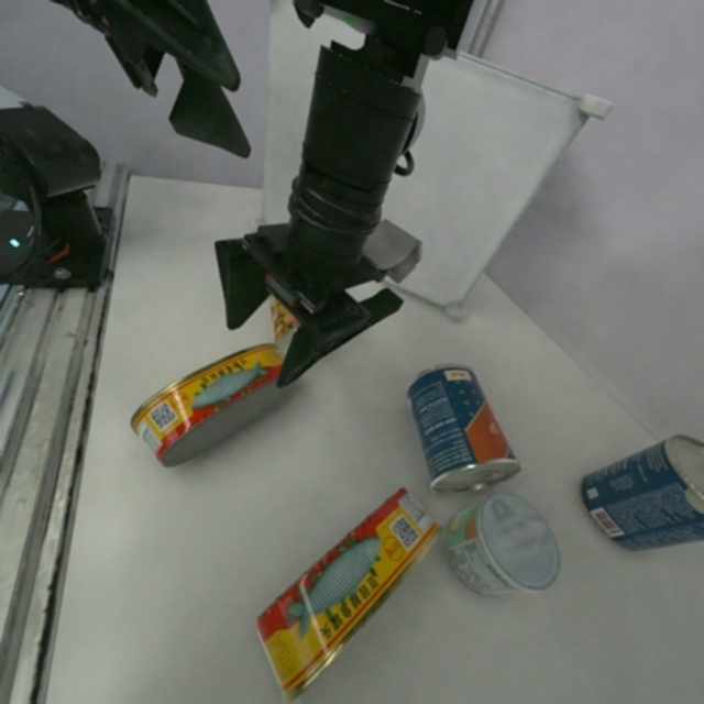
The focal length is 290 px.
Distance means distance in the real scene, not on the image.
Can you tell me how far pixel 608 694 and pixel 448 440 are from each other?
227 mm

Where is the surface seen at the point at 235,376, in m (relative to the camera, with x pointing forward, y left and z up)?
(0.262, 0.103, -0.022)

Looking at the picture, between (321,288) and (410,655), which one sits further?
(410,655)

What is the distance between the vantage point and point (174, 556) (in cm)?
22.6

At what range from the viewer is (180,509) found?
9.70 inches

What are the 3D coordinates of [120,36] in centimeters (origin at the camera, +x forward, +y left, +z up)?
(20.7, 16.2, 22.1)

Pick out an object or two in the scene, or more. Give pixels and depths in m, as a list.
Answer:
- blue can (657, 507): 0.279 m
- small green container (461, 560): 0.253 m

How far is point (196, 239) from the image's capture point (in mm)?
501

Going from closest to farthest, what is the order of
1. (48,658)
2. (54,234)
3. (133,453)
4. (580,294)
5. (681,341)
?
(48,658)
(133,453)
(54,234)
(681,341)
(580,294)

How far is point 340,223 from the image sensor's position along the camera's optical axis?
0.594 ft

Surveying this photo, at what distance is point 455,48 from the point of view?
0.128 metres

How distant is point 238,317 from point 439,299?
1.240 feet

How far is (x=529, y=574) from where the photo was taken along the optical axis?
0.716 ft

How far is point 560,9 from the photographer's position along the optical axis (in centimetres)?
52.8

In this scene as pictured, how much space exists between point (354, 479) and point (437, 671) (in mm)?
148

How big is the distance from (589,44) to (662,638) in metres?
0.825

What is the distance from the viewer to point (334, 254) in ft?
0.651

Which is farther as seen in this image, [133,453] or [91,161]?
[91,161]
